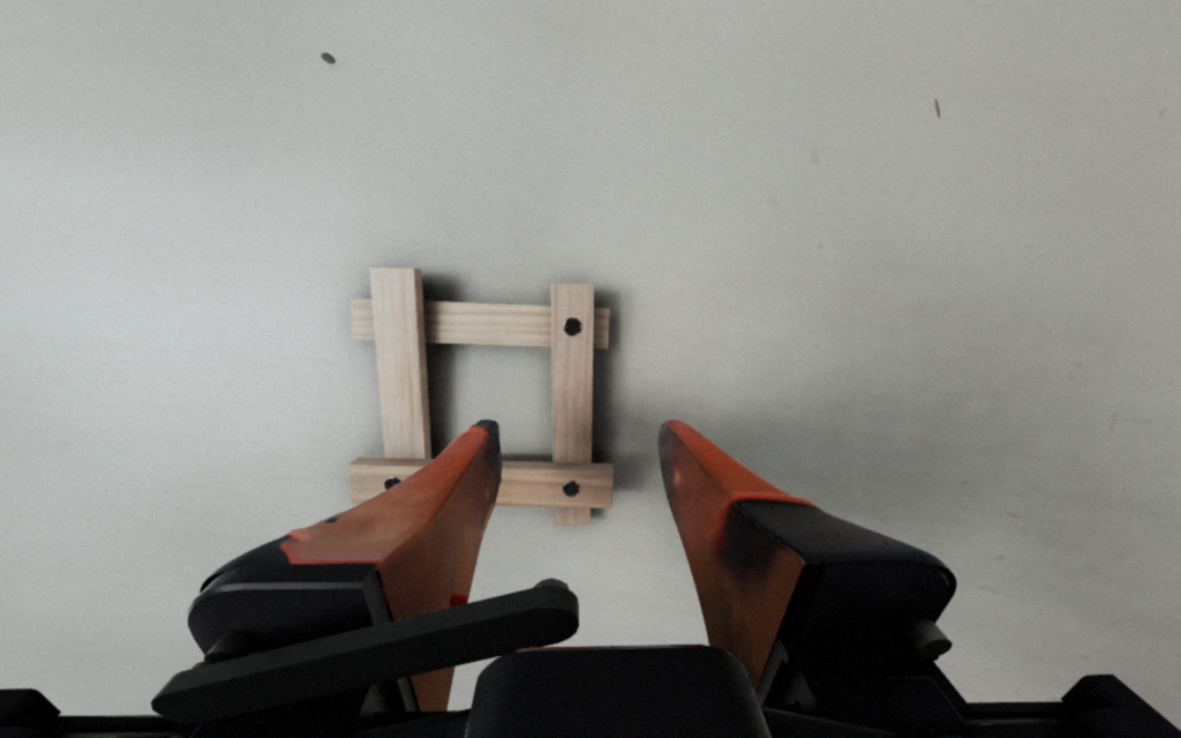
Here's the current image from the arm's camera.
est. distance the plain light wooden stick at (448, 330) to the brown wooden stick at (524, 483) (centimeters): 7.3
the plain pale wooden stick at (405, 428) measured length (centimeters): 8.0
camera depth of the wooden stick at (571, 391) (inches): 5.9
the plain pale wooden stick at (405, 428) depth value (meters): 0.150
